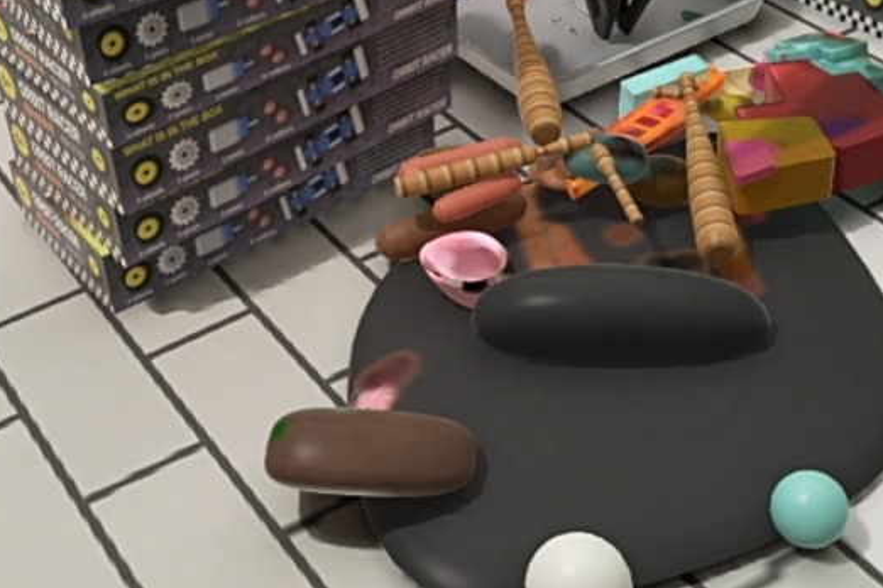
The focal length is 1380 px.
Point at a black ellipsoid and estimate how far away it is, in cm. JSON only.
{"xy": [653, 308], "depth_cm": 68.9}
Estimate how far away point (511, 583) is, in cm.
60.6
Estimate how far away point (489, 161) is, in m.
0.775
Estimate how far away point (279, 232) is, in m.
0.832
